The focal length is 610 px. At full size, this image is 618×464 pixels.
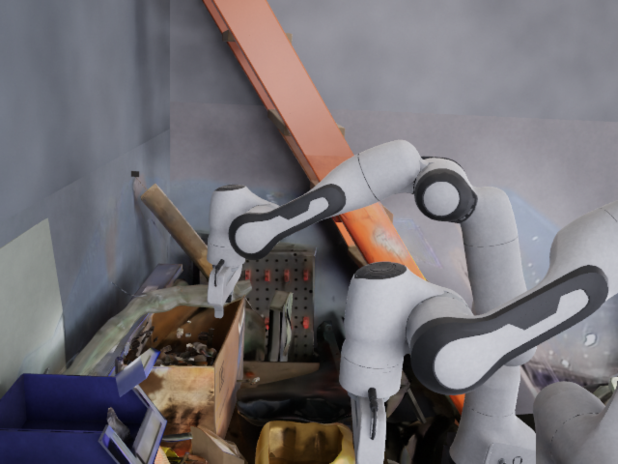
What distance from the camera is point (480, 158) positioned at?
261.0cm

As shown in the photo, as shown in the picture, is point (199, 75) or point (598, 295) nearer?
point (598, 295)

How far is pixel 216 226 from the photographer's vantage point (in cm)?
135.4

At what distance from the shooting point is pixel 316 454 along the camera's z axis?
1369 millimetres

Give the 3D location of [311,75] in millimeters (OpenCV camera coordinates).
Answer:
(9, -603, 2370)

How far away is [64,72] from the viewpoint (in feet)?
3.931

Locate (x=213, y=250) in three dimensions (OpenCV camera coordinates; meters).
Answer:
(-0.213, 0.042, 1.372)

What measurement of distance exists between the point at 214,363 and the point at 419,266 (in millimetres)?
1570

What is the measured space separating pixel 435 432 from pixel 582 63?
64.70 inches

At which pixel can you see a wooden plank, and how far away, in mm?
(185,238), 1872 mm

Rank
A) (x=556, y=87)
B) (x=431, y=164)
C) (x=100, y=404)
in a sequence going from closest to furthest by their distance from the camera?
(x=100, y=404) < (x=431, y=164) < (x=556, y=87)

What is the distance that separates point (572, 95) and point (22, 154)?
2308mm

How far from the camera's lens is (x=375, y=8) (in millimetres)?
2350

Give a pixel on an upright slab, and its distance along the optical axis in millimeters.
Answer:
(276, 316), 1847 millimeters

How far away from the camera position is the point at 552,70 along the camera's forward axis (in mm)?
2571

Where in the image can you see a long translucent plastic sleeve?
(197, 295)

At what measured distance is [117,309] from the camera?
5.507 ft

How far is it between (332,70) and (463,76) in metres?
0.553

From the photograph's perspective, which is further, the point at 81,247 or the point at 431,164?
the point at 81,247

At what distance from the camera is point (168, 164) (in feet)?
7.592
